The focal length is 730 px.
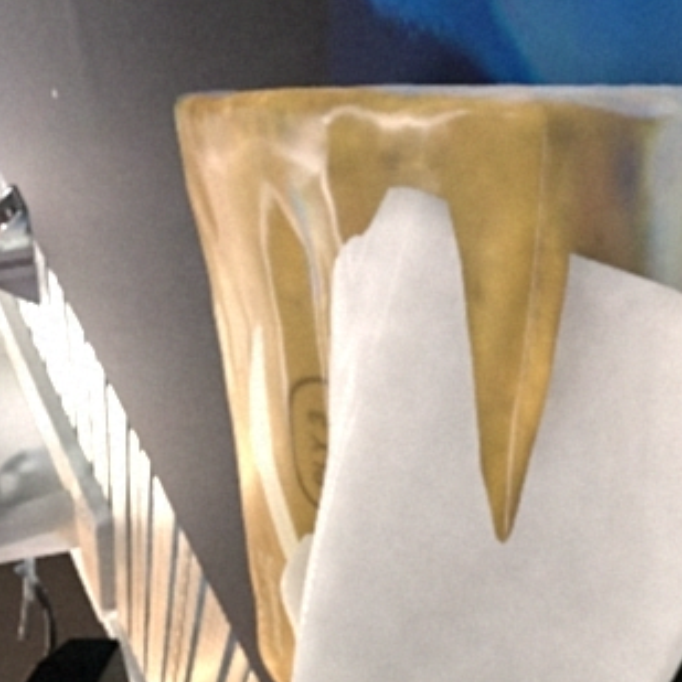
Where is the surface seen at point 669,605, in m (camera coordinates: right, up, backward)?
(0.041, -0.033, -0.084)

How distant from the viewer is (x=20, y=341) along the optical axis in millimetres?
729

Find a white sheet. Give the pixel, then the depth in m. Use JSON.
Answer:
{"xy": [502, 654], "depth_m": 0.095}

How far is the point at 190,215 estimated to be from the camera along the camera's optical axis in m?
0.299

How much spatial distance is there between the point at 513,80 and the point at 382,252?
6.0 cm

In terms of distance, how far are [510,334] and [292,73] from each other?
145 mm

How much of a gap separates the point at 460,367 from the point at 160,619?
559mm

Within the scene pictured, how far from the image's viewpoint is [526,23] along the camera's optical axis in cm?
13.3

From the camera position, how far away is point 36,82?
1.493 ft

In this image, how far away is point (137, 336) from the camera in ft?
1.351

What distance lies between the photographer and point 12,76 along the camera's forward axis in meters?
0.504

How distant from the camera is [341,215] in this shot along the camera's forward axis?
0.341 feet

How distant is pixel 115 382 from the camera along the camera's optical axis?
0.488m

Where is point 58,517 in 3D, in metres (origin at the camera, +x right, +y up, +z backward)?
(-0.245, -0.160, -0.674)
